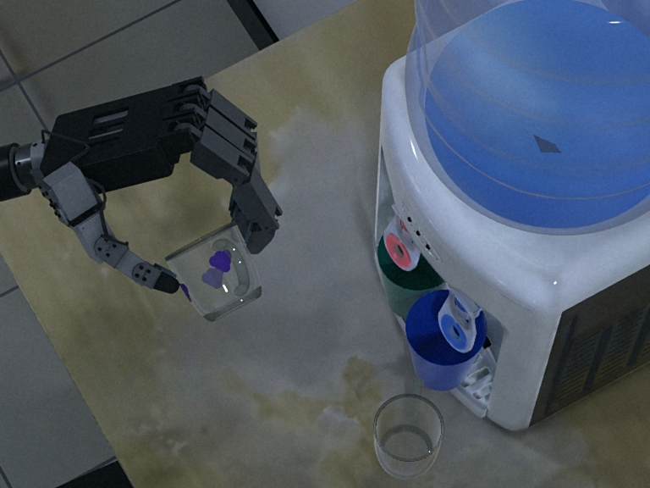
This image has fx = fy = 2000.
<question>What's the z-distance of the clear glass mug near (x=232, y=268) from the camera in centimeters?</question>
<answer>182</answer>
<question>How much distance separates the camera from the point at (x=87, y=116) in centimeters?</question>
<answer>186</answer>
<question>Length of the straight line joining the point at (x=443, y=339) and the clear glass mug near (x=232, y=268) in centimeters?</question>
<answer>33</answer>
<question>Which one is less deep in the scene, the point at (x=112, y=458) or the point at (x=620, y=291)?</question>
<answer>point at (x=620, y=291)</answer>
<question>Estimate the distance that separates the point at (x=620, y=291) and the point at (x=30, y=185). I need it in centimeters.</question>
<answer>55</answer>
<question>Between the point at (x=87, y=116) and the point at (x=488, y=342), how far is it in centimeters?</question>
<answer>48</answer>
